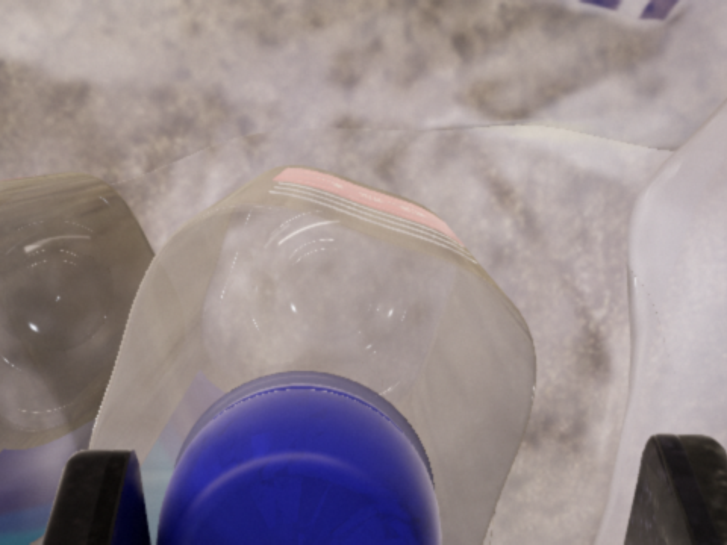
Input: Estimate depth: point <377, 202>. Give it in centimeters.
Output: 22.0 centimeters
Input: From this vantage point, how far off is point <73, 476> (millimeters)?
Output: 97 millimeters
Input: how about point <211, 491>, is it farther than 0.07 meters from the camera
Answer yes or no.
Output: yes
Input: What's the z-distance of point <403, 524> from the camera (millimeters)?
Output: 104 millimeters
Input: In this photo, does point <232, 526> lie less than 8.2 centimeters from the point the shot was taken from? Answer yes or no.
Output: no
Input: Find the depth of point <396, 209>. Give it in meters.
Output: 0.215 meters
